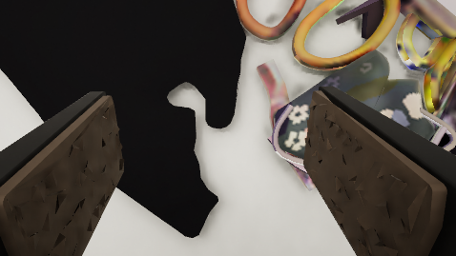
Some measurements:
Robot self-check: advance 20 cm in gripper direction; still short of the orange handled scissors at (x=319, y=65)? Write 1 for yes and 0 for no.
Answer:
0
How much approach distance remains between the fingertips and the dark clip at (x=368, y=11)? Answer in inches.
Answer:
around 5.9 in
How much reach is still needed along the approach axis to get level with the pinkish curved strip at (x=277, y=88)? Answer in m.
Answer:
around 0.119 m
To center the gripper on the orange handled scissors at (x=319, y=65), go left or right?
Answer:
right
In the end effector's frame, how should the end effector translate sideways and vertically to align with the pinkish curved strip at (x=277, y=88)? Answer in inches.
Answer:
right 1.9 in, then down 0.8 in
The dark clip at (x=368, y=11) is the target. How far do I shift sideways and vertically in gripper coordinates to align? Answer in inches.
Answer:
right 4.7 in, then up 1.1 in
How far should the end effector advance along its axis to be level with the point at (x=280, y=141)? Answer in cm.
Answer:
around 9.0 cm
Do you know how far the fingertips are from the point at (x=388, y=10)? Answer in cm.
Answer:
around 19.2 cm
